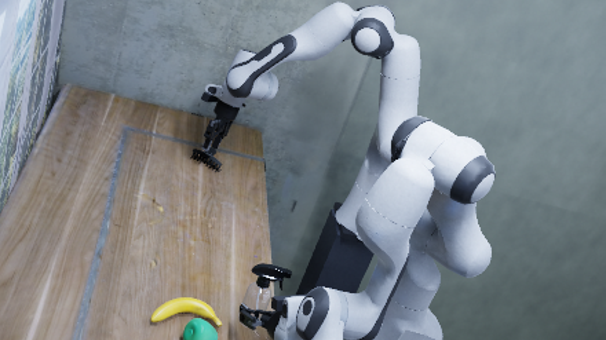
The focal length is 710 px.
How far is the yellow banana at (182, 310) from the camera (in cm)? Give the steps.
Physical size ~ 14.3 cm
Edges: (157, 308), (214, 313)
Size in the image = sqrt((214 - 157)**2 + (313 - 308)**2) = 57 px
Depth = focal length * physical size / size in the image = 710 * 14.3 / 57 = 178.1 cm
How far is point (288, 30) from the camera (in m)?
2.472
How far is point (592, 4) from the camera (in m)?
2.438
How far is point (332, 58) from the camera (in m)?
2.521
